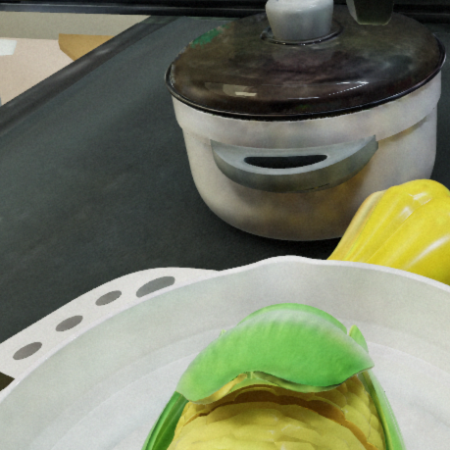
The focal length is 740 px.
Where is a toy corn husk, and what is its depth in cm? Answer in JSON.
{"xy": [277, 359], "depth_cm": 10.8}
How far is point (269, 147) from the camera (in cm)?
26.5
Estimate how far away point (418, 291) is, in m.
0.16
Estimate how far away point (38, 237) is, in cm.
31.9
